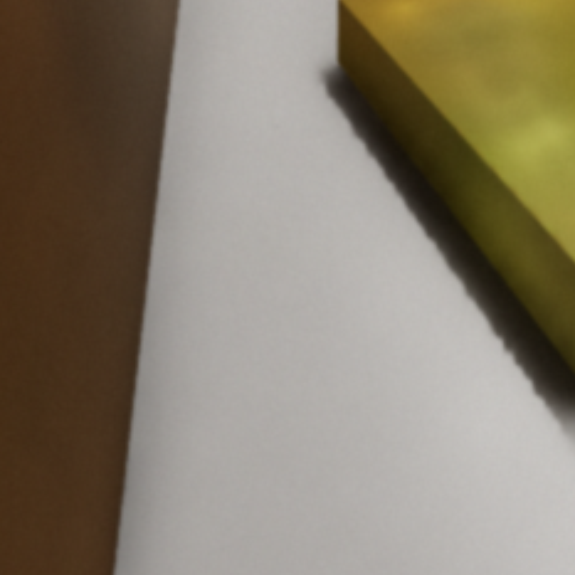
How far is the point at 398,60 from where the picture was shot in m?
0.092

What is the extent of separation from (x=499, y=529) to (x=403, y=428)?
1.4cm

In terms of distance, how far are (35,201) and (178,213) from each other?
41 millimetres

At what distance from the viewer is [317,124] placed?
4.19 inches

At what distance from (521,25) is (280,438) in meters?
0.067

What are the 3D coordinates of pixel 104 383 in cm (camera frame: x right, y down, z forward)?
(-1.8, 1.0, 6.9)

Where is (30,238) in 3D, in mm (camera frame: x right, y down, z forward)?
(-20, -4, 56)

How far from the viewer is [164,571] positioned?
67mm

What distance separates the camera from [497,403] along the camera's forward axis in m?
0.072

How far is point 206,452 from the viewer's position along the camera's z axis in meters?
0.074

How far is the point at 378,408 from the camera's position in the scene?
74mm

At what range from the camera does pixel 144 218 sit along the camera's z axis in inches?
3.57

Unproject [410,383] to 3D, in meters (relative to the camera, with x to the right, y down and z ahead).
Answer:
(0.014, 0.011, 0.075)

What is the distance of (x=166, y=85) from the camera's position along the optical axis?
11.3 cm

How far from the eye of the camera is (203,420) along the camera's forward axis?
0.076 meters
